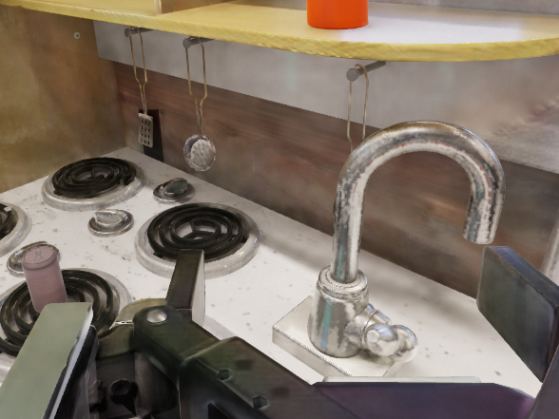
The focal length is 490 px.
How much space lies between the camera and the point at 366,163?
12.12 inches

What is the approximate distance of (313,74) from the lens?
44.6 cm

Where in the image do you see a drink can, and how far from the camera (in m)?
[44, 276], 0.378 m

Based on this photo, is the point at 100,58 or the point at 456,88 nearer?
the point at 456,88

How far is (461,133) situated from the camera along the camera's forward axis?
0.296m

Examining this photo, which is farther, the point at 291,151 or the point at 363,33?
the point at 291,151

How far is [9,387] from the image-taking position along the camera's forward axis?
8.0 centimetres

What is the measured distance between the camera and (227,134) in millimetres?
589

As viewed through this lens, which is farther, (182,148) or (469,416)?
(182,148)

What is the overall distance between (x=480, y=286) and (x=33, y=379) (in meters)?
0.130

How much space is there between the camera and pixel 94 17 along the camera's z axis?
0.395m

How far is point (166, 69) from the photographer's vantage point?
57.5 cm

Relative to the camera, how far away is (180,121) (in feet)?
2.096

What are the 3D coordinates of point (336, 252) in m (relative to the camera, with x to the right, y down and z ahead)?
(0.037, 0.029, 0.347)

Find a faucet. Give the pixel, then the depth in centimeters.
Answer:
(488, 187), 30.8 centimeters

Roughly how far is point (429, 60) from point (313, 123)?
24.7 cm

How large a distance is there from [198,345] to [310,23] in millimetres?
242

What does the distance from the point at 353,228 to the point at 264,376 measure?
253 mm

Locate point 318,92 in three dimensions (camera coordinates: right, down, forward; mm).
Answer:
(34, -107, 451)

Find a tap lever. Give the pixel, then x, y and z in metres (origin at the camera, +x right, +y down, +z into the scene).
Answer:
[395, 336], at (0.068, 0.076, 0.312)
